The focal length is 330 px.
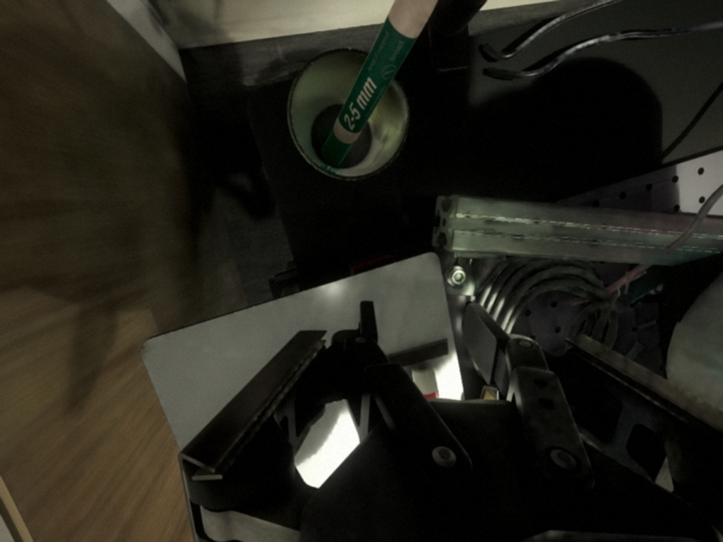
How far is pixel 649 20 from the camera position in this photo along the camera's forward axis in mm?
264

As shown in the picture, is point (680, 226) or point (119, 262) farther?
point (119, 262)

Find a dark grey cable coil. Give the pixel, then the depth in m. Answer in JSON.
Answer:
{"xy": [604, 317], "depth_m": 0.270}

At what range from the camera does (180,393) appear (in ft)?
0.645

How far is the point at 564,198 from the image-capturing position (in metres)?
0.274

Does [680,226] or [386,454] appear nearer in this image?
[386,454]

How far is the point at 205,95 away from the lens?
1007 millimetres

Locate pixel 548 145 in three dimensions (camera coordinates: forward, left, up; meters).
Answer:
(0.272, -0.155, 0.104)

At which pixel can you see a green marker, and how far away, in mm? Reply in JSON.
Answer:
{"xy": [376, 65], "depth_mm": 167}

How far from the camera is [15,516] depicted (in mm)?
260

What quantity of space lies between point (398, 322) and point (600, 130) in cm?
23.6

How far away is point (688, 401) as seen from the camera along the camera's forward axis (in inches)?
3.54

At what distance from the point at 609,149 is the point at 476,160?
12.0 cm

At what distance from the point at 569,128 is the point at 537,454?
288 mm

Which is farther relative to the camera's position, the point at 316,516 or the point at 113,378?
the point at 113,378

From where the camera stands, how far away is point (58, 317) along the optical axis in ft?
1.120

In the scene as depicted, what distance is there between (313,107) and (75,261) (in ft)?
1.158

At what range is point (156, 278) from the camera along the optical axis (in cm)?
55.8

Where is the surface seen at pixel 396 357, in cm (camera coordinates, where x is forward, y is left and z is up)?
(23.9, -2.5, -6.3)
